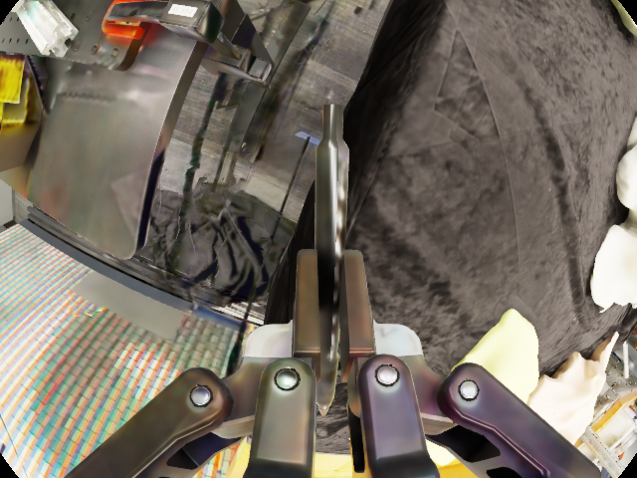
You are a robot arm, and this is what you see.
What's the range from the camera to point <392, 113>? Tell me briefly.
=> It's 13 cm away.
distance point <392, 113> and point <161, 396>
Tell me briefly.
=> It's about 15 cm.
Check which of point <359, 290> and point <161, 396> is farther from the camera. Tell me briefly.
=> It would be point <359, 290>.
How far does point <426, 104> lie from the point of view of this shot? Tell me briefly.
=> The depth is 11 cm.
How far is point <534, 228> away from point <426, 104>? Tell me briefly.
=> Straight line: 11 cm.
